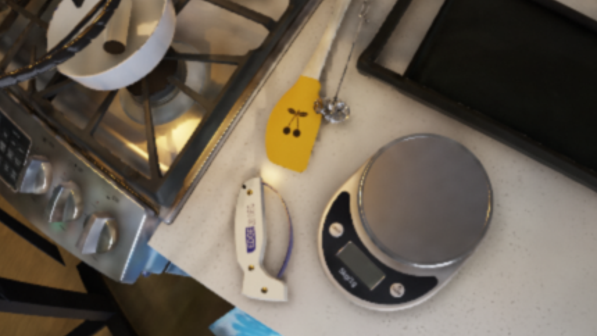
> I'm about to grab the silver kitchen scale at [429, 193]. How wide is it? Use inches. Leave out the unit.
8.0
